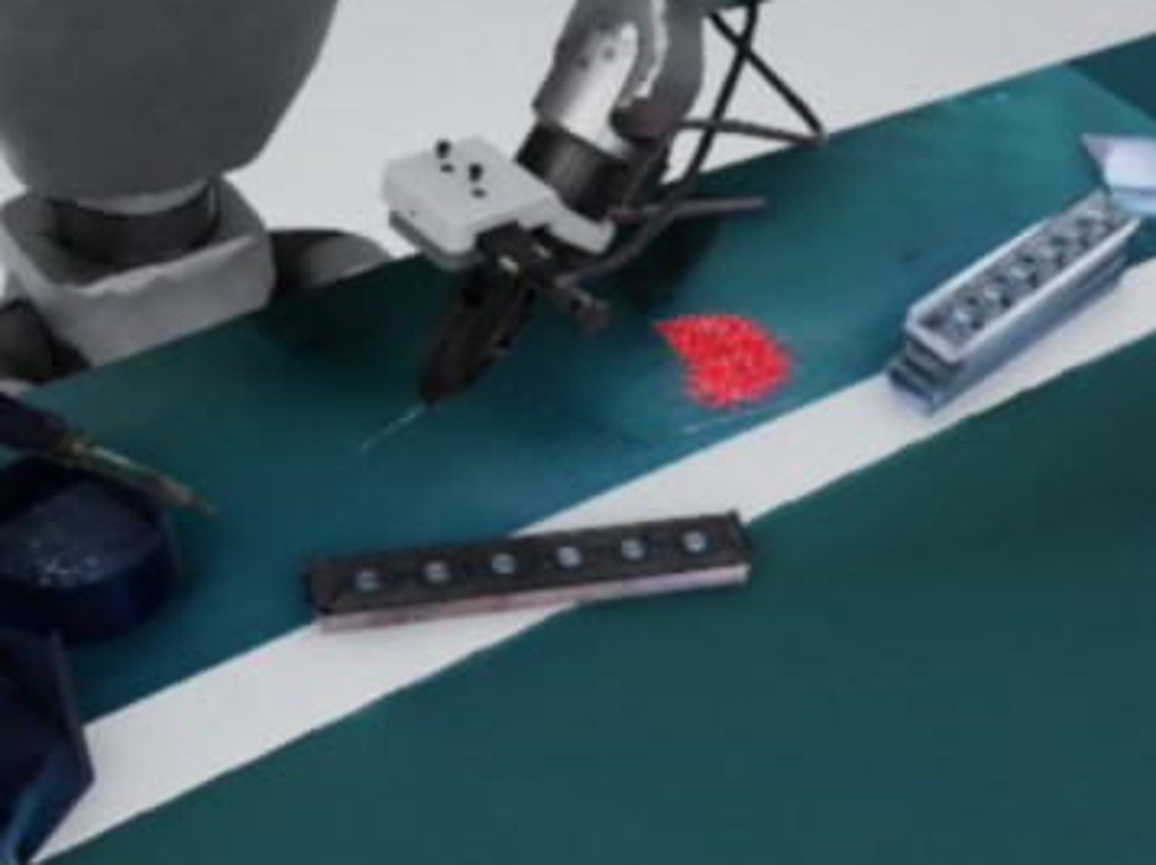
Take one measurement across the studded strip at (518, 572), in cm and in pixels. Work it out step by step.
True size ≈ 20.0 cm
Edges: (307, 597), (751, 546)
Apparent size = √((751 − 307)² + (597 − 546)²) = 447 px
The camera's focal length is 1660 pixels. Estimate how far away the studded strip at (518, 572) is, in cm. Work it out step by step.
Distance from the camera = focal length × true size / apparent size = 1660 × 20.0 / 447 = 74.3 cm
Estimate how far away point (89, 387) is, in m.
0.806
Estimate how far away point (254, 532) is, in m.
0.752
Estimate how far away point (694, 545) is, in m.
0.772
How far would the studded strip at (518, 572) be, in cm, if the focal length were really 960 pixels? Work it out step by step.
Distance from the camera = focal length × true size / apparent size = 960 × 20.0 / 447 = 43.0 cm
